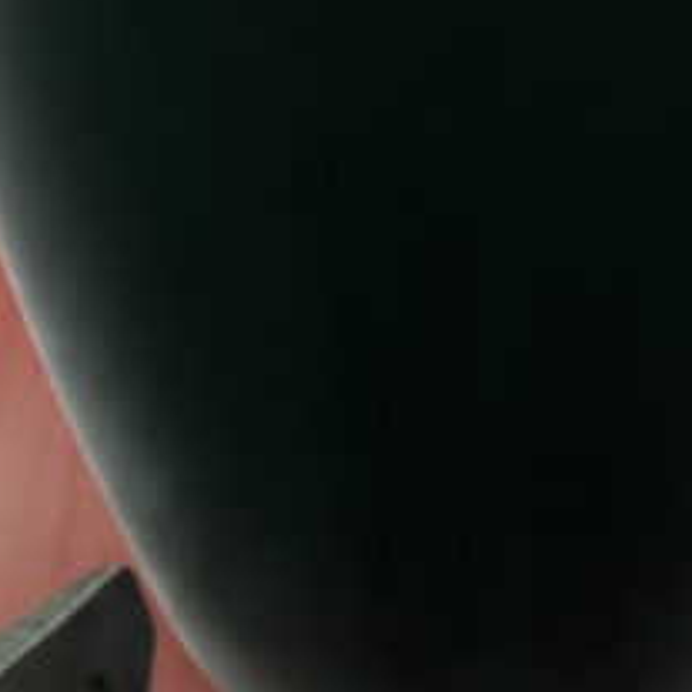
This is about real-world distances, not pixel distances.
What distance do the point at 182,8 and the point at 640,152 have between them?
0.035 m

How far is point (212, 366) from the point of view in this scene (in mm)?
79

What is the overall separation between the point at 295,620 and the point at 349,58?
72mm

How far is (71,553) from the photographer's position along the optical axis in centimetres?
19.6

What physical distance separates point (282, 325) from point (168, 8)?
0.029 meters

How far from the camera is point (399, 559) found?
3.47 inches

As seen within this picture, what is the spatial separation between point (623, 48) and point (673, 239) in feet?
0.056

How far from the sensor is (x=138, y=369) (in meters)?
0.086

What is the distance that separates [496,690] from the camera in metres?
0.102

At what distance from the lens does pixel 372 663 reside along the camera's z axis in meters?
0.103

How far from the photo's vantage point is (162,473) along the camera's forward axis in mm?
97

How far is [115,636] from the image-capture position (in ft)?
0.321

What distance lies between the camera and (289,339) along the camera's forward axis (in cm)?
7.3

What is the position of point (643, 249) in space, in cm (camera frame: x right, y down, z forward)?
(2.3, -0.8, 6.3)

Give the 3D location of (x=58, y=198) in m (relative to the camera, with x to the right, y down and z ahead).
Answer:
(-0.028, -0.015, 0.077)

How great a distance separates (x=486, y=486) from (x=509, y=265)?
0.98 inches

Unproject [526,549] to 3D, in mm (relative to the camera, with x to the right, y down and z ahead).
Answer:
(19, 21, 84)
